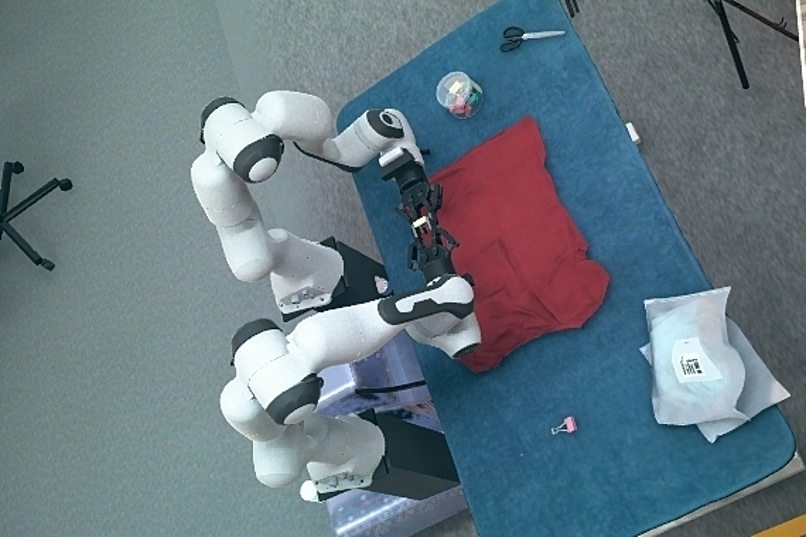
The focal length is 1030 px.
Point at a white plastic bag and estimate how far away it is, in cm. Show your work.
Location: (703, 386)
Edge pixels: (688, 295), (702, 422)
Size in pixels = √((702 − 688)² + (422 − 295)²) = 128 px
Real size ≈ 27.6 cm
Distance = focal length × real size / size in pixels = 1030 × 27.6 / 128 = 222.1 cm
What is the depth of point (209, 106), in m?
2.222
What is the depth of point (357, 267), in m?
2.807
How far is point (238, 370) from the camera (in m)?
1.990
